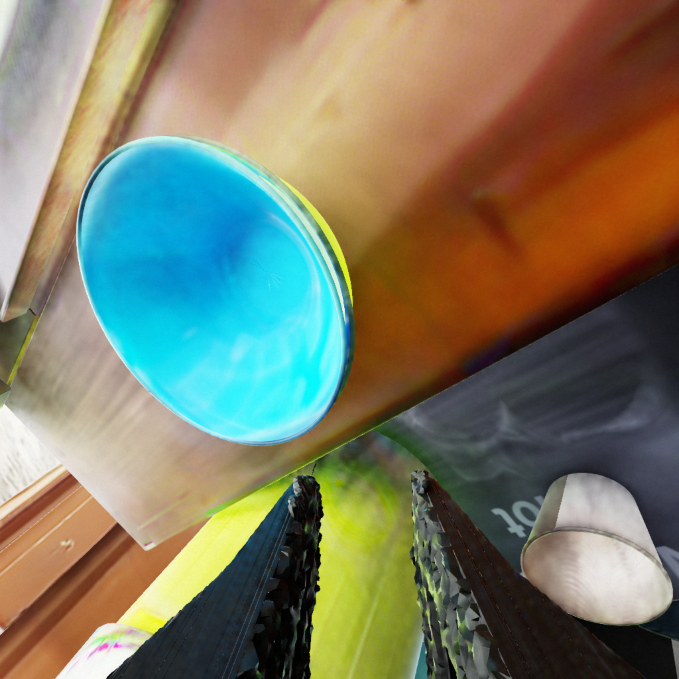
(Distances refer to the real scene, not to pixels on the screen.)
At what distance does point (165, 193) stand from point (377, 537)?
27.9 cm

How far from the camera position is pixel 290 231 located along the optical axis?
0.614 feet

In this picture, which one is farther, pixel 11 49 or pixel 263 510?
pixel 263 510

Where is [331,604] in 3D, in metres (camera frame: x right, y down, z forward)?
(-0.005, 0.169, 0.289)

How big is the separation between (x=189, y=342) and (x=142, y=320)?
0.023m

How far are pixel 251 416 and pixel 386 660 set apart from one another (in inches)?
8.28

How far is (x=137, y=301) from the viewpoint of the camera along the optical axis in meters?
0.203

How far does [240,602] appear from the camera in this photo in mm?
54

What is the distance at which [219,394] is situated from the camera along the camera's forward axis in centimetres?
20.7

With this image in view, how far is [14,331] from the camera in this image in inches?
13.90

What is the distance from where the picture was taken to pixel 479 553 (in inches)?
2.49

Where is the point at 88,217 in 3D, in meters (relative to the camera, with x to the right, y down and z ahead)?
(-0.096, -0.047, 0.173)

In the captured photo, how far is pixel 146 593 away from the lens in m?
0.316

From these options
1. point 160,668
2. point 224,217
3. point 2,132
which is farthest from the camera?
point 2,132

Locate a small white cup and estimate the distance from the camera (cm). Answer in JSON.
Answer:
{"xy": [578, 518], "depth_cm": 31.6}

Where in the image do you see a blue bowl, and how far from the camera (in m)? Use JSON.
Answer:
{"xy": [207, 243], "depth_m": 0.205}

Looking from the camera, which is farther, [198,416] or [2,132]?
[2,132]

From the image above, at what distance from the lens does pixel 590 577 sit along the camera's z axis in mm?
360

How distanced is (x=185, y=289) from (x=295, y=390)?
73mm
